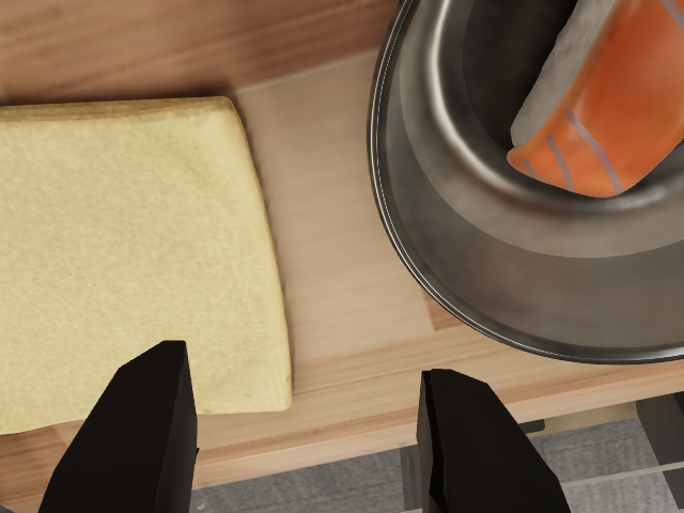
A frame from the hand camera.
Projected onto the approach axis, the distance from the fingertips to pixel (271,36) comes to 7.1 cm.
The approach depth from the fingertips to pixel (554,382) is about 7.0 cm.
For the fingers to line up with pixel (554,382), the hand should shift 7.4 cm to the right.
